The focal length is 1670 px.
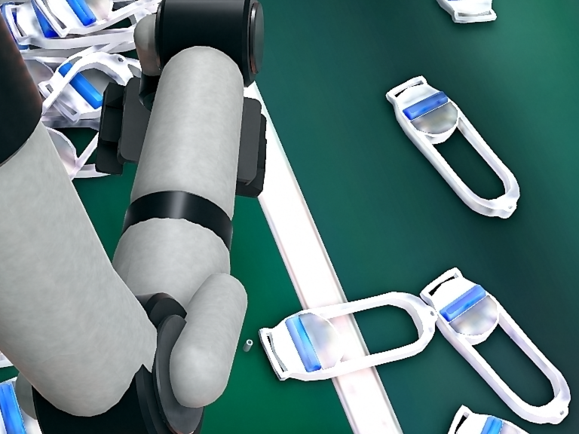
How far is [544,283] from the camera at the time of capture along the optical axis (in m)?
1.43

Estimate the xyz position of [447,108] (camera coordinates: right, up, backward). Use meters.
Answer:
(0.140, 0.096, -1.488)

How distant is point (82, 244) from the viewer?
77.5 centimetres

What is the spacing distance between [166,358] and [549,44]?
0.83 meters

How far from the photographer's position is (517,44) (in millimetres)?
1578

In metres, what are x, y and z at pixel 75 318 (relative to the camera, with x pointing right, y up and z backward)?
(-0.100, -0.047, -0.784)

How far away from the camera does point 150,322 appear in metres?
0.85

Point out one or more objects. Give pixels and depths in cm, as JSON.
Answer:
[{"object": "buckle", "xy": [457, 310], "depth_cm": 136.4}]

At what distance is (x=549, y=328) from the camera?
140.3 cm

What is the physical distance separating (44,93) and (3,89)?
0.66 m

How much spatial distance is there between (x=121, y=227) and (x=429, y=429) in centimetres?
29.1

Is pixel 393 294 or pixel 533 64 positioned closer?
pixel 393 294

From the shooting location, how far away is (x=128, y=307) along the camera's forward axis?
821 millimetres

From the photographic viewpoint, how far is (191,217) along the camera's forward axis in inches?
37.46

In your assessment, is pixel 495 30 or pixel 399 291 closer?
pixel 399 291

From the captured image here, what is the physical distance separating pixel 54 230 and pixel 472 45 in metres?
0.87

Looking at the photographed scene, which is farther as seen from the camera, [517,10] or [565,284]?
[517,10]

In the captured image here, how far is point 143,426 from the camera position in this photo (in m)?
0.84
